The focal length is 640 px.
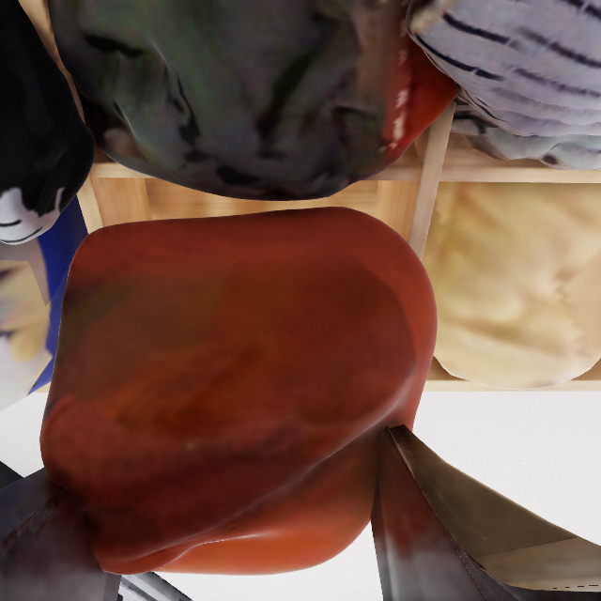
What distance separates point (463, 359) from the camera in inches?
7.25

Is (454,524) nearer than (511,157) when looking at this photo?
Yes

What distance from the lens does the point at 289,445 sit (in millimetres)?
97

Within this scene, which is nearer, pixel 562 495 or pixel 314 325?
pixel 314 325

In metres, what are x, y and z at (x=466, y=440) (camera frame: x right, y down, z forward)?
(0.083, 0.070, 0.320)

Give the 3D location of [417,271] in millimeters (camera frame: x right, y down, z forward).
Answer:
(22, -5, 121)

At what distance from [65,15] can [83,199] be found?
40 millimetres

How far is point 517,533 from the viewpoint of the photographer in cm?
7.9

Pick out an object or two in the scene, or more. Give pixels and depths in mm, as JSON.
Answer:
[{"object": "rust-red folded underwear", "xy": [330, 328], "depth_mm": 110}]

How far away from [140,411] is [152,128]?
54 millimetres

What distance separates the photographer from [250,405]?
0.317 ft

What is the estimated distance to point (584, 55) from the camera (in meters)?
0.093

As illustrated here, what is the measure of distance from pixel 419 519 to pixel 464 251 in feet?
0.306

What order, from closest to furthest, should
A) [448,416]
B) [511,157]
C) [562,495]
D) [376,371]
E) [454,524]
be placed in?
[454,524] < [376,371] < [511,157] < [448,416] < [562,495]

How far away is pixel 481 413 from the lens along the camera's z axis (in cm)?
30.2

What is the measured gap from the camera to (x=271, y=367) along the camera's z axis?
104 mm

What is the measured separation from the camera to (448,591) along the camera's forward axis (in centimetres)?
8.4

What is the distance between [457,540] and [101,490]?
0.171ft
